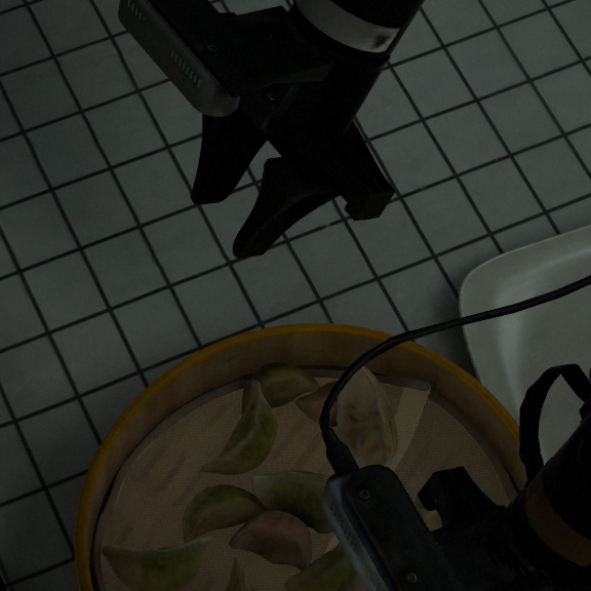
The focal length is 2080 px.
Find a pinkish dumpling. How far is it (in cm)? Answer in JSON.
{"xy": [273, 526], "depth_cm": 114.4}
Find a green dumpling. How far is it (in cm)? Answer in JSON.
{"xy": [160, 563], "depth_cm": 111.8}
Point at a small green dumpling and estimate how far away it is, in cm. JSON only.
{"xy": [208, 518], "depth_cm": 115.1}
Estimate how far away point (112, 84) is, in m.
1.341
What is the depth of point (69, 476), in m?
1.202
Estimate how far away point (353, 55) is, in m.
1.046
